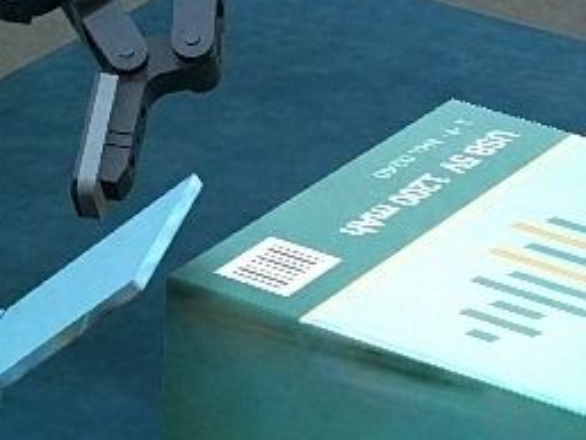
### what's the real distance the spot at pixel (215, 1) to the spot at pixel (121, 23)
Roughly 1.1 inches.

### Between the spot at pixel (425, 192) and the spot at pixel (174, 302), how far is it?
I get 3.8 inches.

### What's the range from the camera to the spot at pixel (174, 302)?
Close to 34.5 inches.

### what's the real distance the spot at pixel (575, 363) to the spot at pixel (578, 336)
approx 0.6 inches

### Looking at this photo, what's the depth of the spot at pixel (215, 1)?
It's 36.8 inches away.

### 80 inches — is the spot at pixel (578, 336) closer than that to the camera? Return a boolean.
True

### What's the depth to the spot at pixel (121, 23)?
36.8 inches.

